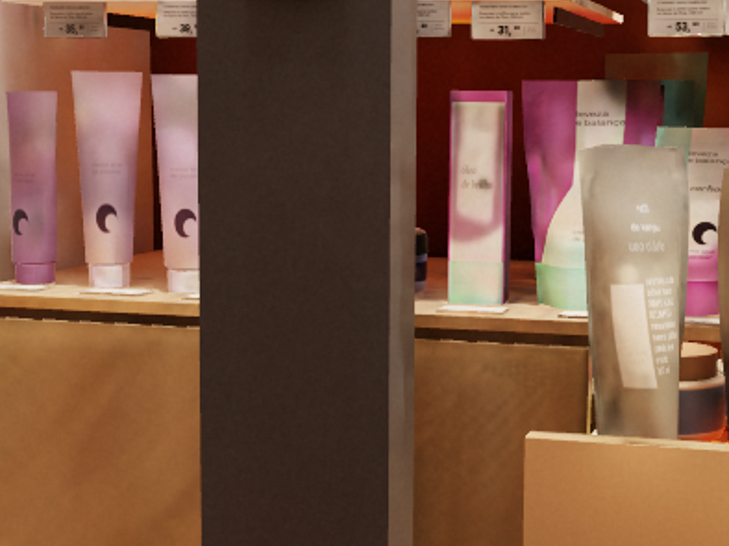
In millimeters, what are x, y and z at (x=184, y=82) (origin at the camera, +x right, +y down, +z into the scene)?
(-172, -182, 1397)

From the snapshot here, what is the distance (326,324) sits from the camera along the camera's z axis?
104.9cm

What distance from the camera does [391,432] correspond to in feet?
3.486

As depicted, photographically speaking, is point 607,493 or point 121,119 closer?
point 607,493

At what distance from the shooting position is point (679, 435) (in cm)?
105.8

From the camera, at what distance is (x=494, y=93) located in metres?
1.313

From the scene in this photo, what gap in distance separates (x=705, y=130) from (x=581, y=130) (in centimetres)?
11.0

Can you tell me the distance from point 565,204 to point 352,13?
14.21 inches

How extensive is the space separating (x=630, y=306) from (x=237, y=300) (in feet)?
0.924

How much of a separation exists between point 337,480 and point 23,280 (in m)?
0.537

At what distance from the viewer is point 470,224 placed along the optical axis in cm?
133.1

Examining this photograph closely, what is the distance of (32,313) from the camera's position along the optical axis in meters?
1.388

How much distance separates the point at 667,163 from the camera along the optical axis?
1.026m

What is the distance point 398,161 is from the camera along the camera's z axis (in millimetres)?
1069

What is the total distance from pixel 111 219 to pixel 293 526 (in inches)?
18.67

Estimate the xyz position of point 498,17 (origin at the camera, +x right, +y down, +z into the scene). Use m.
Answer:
(0.118, -0.225, 1.279)

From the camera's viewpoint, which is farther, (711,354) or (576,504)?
(711,354)

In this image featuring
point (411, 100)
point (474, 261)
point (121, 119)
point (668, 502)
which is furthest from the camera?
point (121, 119)

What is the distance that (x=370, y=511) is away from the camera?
3.475 feet

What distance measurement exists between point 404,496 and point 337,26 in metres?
0.371

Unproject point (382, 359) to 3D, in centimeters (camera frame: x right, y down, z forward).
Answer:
(1.3, 6.2, 104.5)

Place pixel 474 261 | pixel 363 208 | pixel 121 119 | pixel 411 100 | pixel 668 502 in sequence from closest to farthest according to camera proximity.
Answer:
pixel 668 502 < pixel 363 208 < pixel 411 100 < pixel 474 261 < pixel 121 119
